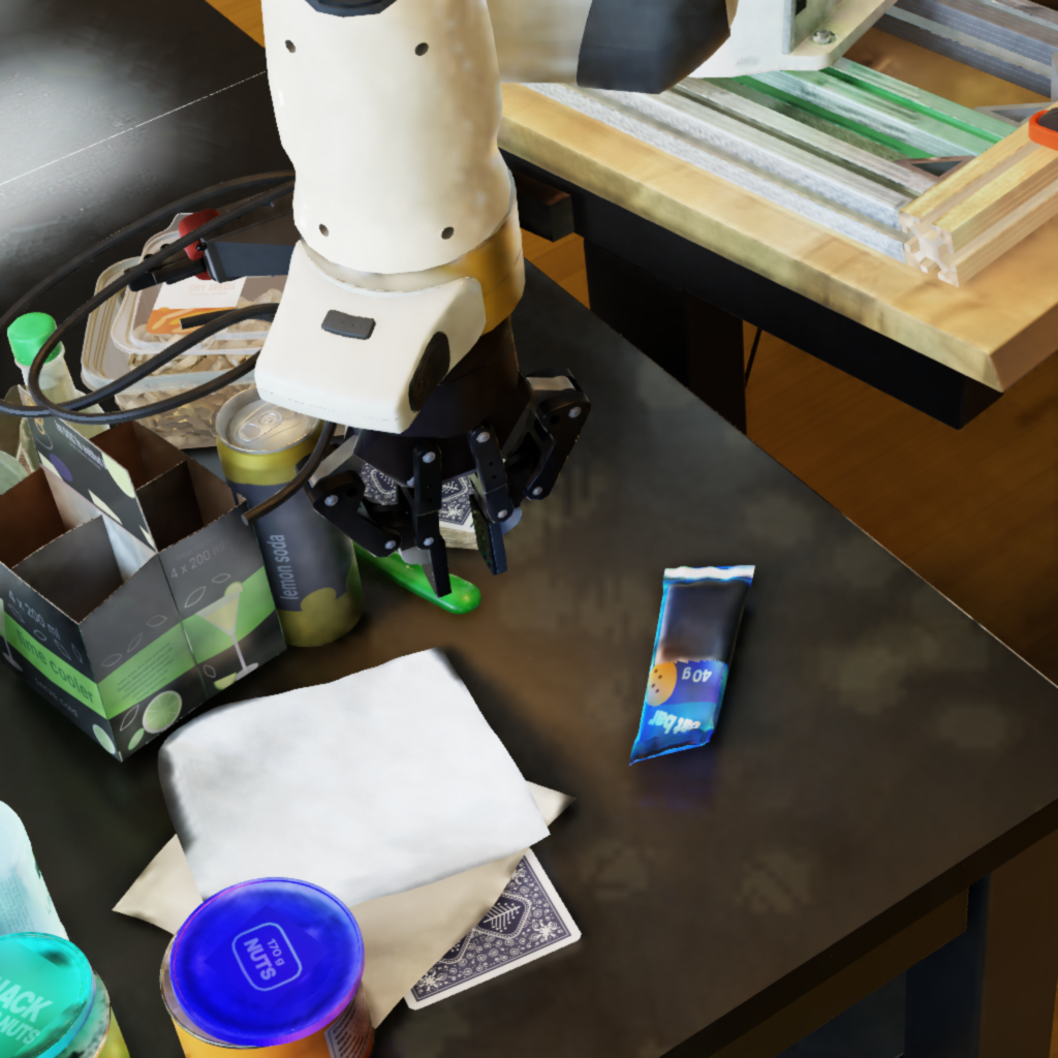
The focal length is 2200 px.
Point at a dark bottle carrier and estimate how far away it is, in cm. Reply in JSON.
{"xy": [116, 561], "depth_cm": 114.7}
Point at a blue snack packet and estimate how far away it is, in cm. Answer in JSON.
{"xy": [710, 591], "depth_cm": 117.8}
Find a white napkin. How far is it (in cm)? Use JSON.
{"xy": [296, 767], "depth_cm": 112.3}
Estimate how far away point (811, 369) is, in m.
2.493
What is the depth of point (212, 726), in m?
1.142
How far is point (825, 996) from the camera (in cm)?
109.2
